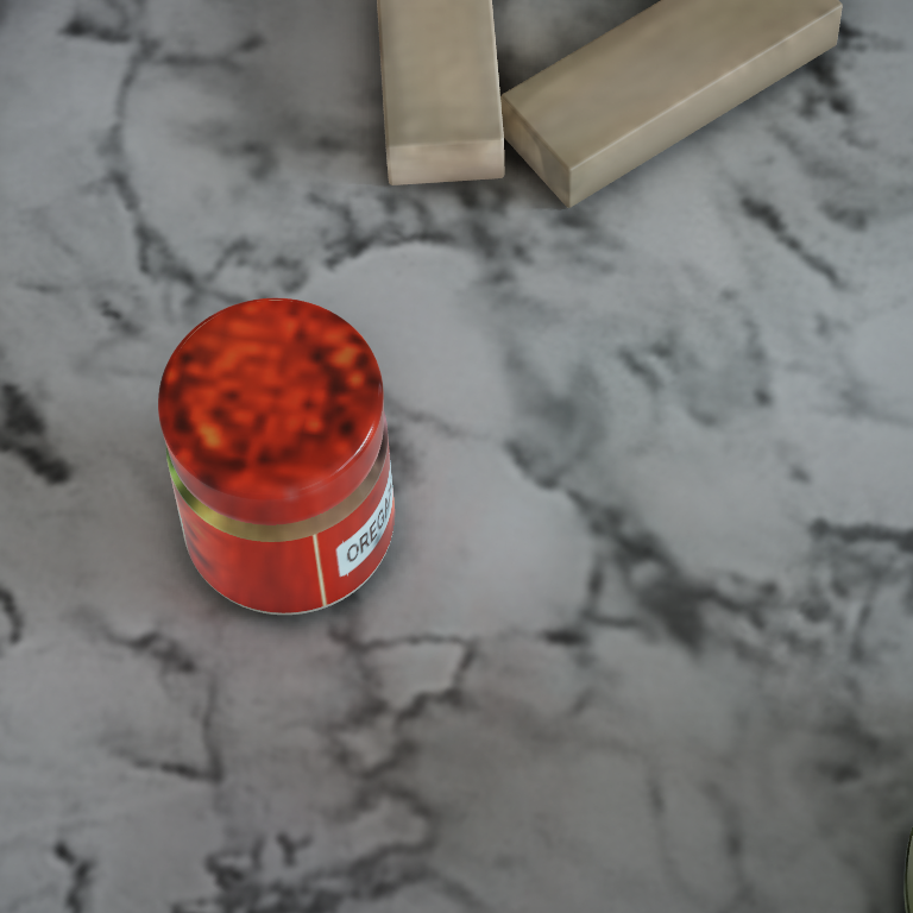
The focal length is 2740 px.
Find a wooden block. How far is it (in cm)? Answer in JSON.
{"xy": [653, 94], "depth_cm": 59.9}
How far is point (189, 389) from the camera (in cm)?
52.1
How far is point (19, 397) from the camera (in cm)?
58.3
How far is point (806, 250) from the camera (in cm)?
59.6
